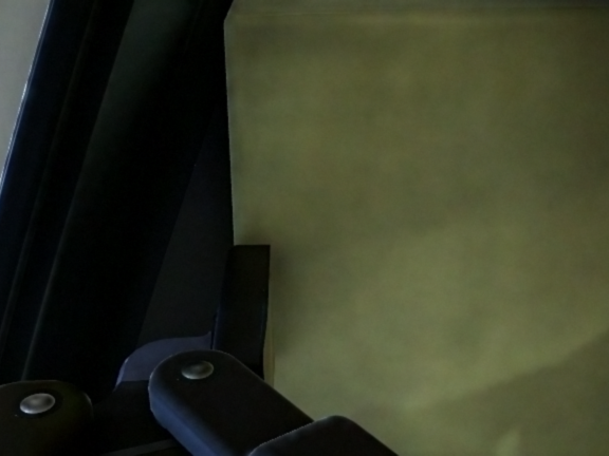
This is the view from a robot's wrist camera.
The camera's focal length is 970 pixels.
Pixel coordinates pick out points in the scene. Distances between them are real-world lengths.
the spot at (521,62) → the spot at (463,358) length: 5 centimeters
depth to the spot at (360,97): 15 centimeters
the spot at (573,121) depth value: 15 centimeters
depth gap the spot at (508,392) vs the spot at (40,157): 3 centimeters
range the spot at (508,392) to the spot at (573,121): 5 centimeters
depth at the spot at (557,141): 15 centimeters
estimated depth of the spot at (521,62): 14 centimeters
camera range to the spot at (463,358): 16 centimeters
